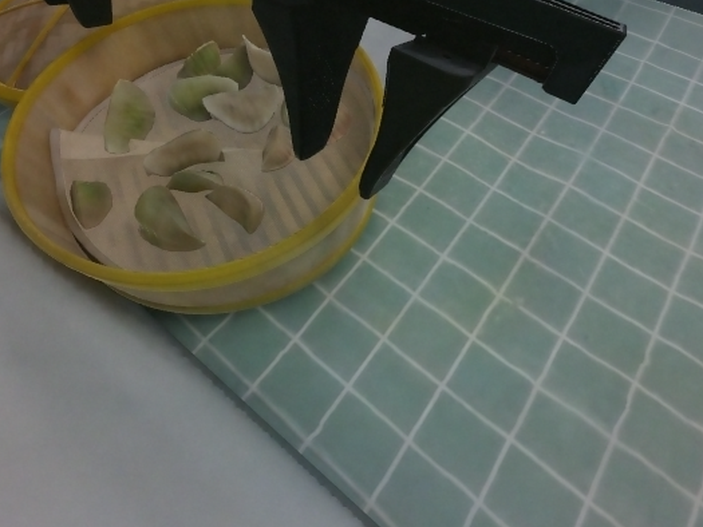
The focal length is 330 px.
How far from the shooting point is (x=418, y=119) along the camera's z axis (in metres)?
0.111

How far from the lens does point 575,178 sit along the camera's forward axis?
28.1 centimetres

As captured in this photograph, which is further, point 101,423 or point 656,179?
point 656,179

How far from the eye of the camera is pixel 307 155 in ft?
0.543

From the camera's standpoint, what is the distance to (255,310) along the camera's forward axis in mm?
236

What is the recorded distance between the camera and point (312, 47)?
122mm

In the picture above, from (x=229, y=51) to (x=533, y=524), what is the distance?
420 millimetres

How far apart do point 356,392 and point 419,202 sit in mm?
153

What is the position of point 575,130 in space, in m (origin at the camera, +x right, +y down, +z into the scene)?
(0.203, -0.123, 0.304)

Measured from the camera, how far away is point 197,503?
0.093 m

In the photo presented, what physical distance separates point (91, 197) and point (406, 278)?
231mm

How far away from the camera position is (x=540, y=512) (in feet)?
0.652

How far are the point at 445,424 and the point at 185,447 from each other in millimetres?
155

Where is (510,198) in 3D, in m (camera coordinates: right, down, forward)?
(0.130, -0.055, 0.275)

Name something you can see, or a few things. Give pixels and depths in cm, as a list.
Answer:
- beige dumpling (251, 206): 21.7 cm
- green dumpling (85, 195): 21.6 cm
- bamboo steamer basket (303, 261): 20.5 cm

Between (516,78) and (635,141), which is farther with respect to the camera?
(516,78)

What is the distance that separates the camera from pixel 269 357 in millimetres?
223

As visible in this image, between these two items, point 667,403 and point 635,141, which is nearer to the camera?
point 667,403
